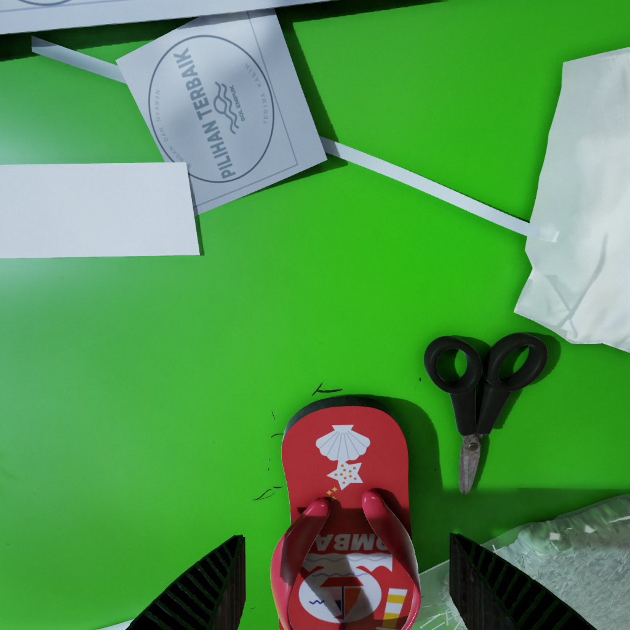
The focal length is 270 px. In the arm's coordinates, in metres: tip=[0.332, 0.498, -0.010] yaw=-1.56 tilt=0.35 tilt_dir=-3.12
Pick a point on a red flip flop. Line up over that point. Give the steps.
Red flip flop: pixel (368, 572)
Where the gripper would land: (342, 523)
Gap right in the picture ~ 0.015 m
Gap up in the picture ~ -0.031 m
Picture right, in the arm's axes = (cos(yaw), sin(yaw)) = (cos(-1.56), sin(-1.56)) = (0.011, -1.000)
Picture up, in the arm's axes = (-sin(yaw), cos(yaw)) = (1.000, 0.011)
Move = gap right * picture right + gap up * picture up = 0.015 * (0.011, -1.000) + (-0.031) * (1.000, 0.011) = (-0.031, -0.015) m
Target = tip + move = (0.332, 0.498) + (-0.031, -0.015) = (0.301, 0.483) m
Distance to move = sqrt((-0.031)**2 + (-0.015)**2) = 0.034 m
Lined up to begin with (within 0.02 m)? 0.034 >= 0.02, so no
